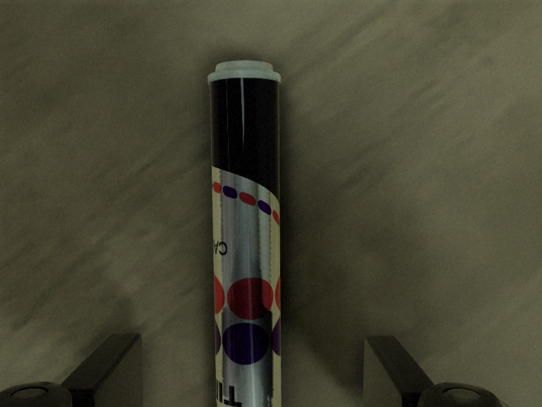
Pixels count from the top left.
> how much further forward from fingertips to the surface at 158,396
Approx. 0.006 meters
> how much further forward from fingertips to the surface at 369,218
Approx. 0.006 meters
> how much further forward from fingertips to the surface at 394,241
Approx. 0.006 meters
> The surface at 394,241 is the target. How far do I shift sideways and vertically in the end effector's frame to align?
0.034 meters to the right / 0.030 meters up
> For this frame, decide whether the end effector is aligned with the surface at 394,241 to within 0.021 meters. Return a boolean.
False
